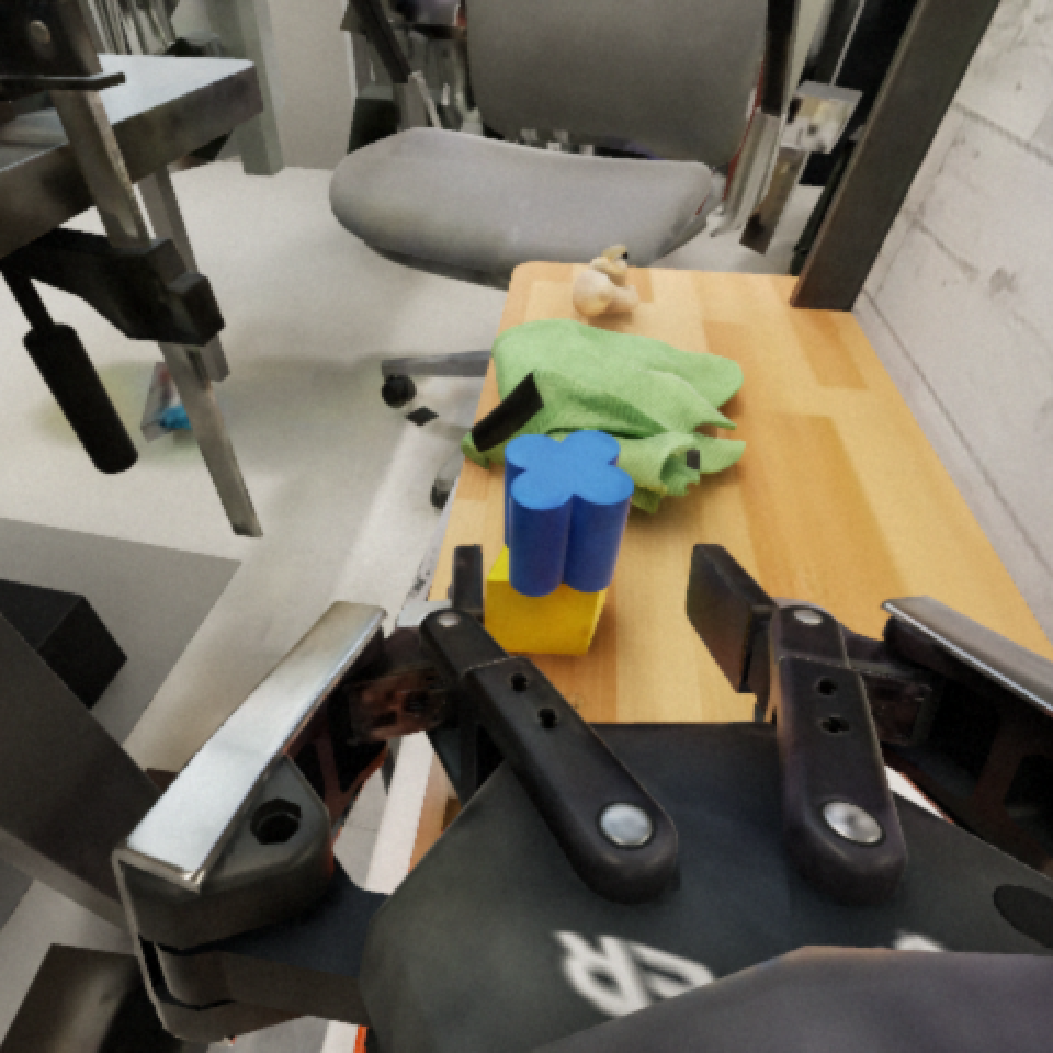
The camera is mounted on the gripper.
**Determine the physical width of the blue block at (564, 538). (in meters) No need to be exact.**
0.04 m

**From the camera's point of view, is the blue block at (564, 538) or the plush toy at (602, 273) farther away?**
the plush toy

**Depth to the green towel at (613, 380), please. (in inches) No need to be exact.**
12 in

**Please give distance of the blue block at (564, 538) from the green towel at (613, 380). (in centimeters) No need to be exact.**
14 cm

